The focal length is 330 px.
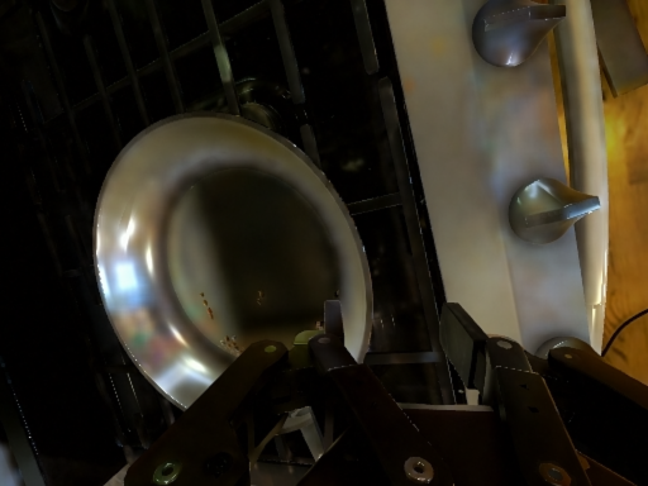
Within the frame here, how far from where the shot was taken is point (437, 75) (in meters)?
0.234

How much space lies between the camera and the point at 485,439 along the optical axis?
0.078 m

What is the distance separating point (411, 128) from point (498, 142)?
0.201 feet

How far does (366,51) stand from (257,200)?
0.144 meters

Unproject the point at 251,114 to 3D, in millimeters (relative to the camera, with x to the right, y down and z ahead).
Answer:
(-68, -120, 307)

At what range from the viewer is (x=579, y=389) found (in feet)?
0.342

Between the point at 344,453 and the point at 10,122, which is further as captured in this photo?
the point at 10,122

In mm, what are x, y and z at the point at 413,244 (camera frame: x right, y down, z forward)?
(68, 1, 252)

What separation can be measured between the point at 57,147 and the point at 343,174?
1.305ft

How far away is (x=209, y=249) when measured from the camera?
0.319 m

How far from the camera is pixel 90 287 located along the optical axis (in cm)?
40.4

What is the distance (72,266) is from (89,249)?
0.093 ft

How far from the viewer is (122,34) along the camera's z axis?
1.021ft

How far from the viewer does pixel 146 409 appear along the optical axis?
18.95 inches

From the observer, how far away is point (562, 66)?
27.7 cm

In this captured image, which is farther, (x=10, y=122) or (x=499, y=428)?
(x=10, y=122)

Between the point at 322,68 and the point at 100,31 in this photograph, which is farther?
the point at 100,31
